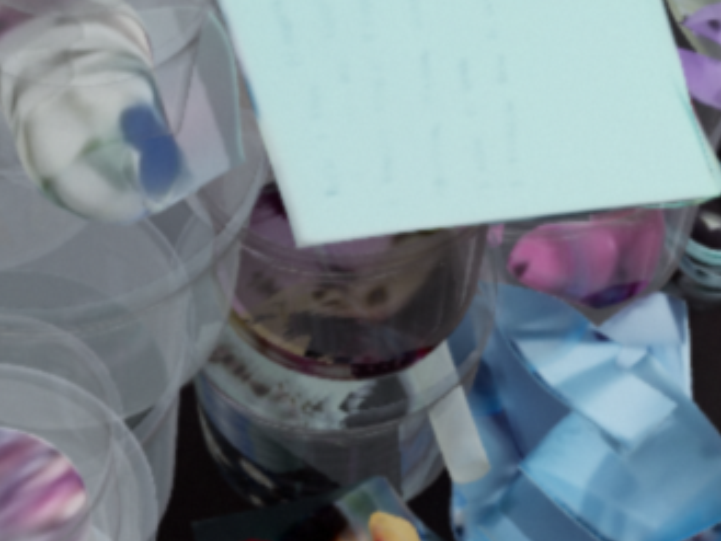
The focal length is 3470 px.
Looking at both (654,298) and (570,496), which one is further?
(654,298)

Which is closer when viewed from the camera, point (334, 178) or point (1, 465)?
point (1, 465)

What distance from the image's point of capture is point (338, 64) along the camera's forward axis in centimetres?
112.6

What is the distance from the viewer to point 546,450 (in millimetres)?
1194

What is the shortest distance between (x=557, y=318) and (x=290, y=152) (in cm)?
18.6

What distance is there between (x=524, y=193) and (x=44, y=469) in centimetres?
18.7

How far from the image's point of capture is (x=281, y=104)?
1.112 meters

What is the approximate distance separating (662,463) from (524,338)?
72mm

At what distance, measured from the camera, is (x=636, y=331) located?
1269 mm

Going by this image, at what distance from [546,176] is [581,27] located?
0.217 feet

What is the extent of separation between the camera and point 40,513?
3.348 feet

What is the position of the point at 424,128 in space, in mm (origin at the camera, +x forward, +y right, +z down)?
(1117, 20, -46)

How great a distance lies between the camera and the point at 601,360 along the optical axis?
123.9 cm

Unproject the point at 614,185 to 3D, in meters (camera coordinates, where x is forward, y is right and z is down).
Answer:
(1.122, 0.082, -0.028)

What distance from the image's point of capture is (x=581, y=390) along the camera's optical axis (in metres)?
1.217

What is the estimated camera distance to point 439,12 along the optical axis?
3.764 ft

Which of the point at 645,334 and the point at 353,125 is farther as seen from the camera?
the point at 645,334
